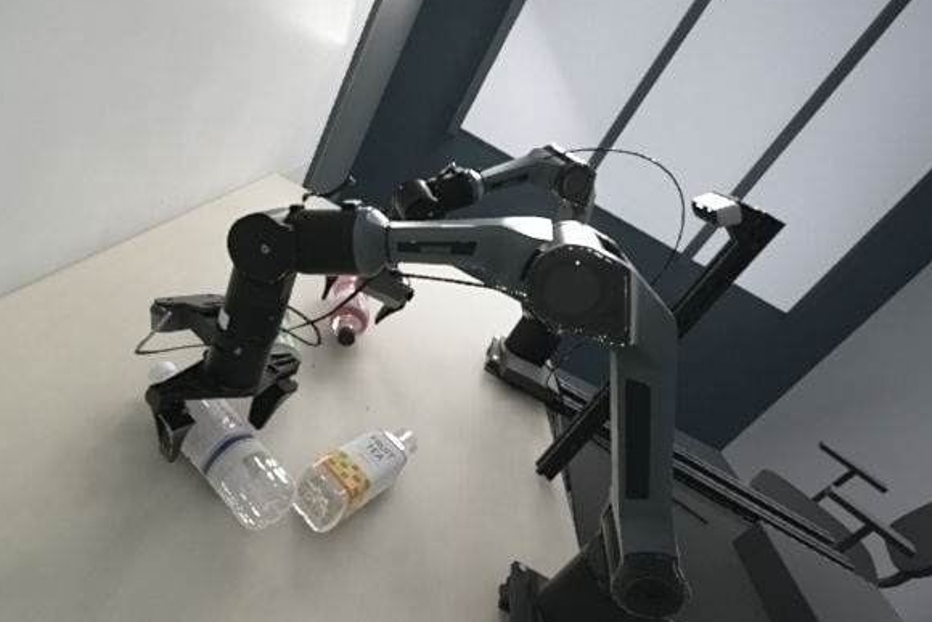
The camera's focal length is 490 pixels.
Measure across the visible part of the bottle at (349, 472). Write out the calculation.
Actual size ≈ 7.1 cm
Endpoints: (334, 451), (369, 499)
Size in pixels = √((369 - 334)² + (499 - 451)²) = 59 px
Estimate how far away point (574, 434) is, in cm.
77.0
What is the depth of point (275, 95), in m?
1.141
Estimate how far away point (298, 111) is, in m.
1.367
